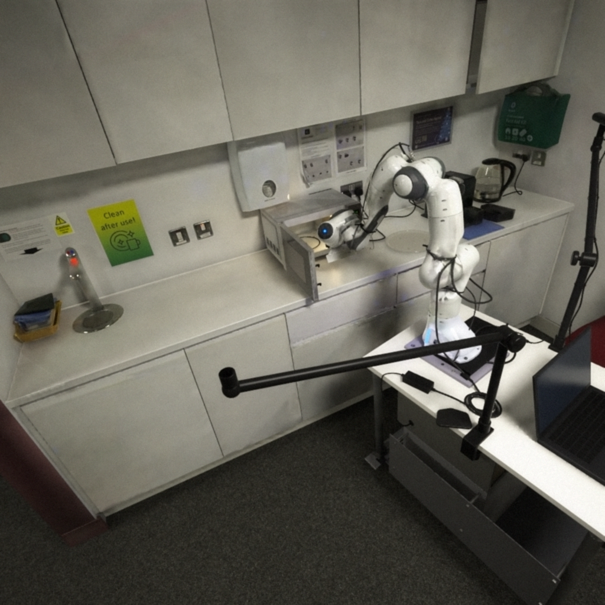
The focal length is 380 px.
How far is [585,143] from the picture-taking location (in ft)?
6.681

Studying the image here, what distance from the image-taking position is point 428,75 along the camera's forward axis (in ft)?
5.713

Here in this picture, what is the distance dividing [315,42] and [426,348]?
1.285 m

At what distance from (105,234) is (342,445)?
1.599 metres

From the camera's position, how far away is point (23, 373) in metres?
1.453

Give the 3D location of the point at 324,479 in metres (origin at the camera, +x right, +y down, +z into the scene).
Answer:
(0.112, 0.894, 1.920)

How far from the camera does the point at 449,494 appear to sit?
1.386 m

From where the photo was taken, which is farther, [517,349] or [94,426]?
[94,426]

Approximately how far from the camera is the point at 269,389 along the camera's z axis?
1.849 meters

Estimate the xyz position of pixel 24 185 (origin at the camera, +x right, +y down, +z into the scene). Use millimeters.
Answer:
(-1124, -474, 1536)

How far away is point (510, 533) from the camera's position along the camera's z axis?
156.7 centimetres

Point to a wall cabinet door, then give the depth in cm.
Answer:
(181, 89), 136.5 cm

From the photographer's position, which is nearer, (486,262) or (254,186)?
(254,186)

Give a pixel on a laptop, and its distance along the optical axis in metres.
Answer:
[570,420], 1.172 metres

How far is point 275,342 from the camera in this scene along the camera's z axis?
5.669ft

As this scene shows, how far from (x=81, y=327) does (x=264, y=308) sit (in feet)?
2.673

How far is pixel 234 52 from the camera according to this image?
1.377m

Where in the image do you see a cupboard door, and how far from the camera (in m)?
(164, 421), 1.674 m

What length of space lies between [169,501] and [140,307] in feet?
3.255

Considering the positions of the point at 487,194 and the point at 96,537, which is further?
the point at 487,194
